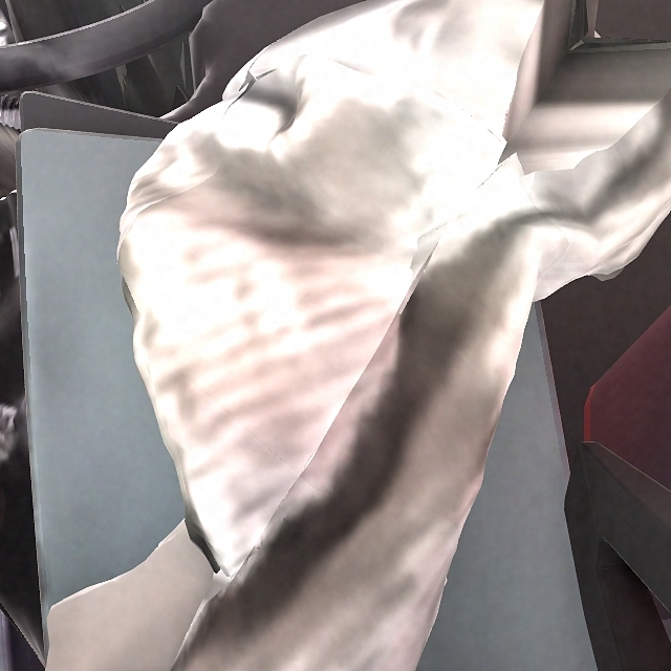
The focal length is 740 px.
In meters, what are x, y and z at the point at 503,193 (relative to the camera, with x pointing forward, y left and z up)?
(0.097, -0.022, 0.019)

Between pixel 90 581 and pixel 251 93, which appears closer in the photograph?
pixel 251 93

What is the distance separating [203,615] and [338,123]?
2.60 inches

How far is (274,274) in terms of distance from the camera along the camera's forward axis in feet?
0.310

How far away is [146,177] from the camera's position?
113 mm

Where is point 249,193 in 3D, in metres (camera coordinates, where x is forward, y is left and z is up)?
(0.104, 0.012, 0.020)

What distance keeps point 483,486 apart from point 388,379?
5.9 centimetres

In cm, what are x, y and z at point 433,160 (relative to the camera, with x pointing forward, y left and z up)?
(9.7, -1.3, 2.3)

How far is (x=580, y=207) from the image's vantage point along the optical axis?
0.098m

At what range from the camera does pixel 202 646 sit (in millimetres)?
94

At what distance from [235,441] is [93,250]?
0.086 m

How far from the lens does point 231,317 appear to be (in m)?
0.093

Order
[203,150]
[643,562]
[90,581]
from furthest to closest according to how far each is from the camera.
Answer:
1. [90,581]
2. [203,150]
3. [643,562]

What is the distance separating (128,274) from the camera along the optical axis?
0.094 meters

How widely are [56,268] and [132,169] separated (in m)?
0.029

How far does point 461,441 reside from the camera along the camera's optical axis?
0.089 m

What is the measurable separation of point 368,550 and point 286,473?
0.043 ft

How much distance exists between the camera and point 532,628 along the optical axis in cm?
13.5

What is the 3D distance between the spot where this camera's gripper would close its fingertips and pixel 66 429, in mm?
51

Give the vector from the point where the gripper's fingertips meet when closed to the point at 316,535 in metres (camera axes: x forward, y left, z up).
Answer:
(-0.025, -0.006, -0.003)

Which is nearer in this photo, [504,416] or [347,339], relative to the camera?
[347,339]

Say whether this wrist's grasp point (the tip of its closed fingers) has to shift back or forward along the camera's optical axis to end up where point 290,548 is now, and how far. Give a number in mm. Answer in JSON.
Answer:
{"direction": "back", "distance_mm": 23}

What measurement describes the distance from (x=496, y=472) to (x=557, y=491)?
0.012m

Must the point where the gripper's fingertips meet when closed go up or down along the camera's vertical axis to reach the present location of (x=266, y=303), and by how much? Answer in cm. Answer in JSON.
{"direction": "up", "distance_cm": 2.5}

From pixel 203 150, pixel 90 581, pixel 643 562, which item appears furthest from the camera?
pixel 90 581

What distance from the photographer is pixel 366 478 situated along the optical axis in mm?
90
